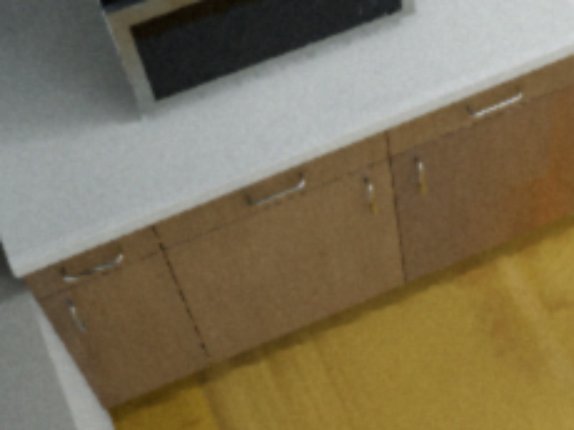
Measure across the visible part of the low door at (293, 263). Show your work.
Real span: about 44.1 cm
Edges: (187, 307), (396, 221)
Span in pixels = sqrt((396 - 187)^2 + (307 - 221)^2) = 226 px
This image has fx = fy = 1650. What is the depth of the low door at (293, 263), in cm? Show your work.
Distance from the camera = focal length * real span / span in pixels = 1650 * 44.1 / 226 = 322.0 cm
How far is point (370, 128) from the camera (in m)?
2.864
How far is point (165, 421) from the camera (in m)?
3.527
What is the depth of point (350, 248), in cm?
328.9
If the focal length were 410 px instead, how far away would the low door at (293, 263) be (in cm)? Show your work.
Distance from the camera = focal length * real span / span in pixels = 410 * 44.1 / 226 = 80.0 cm
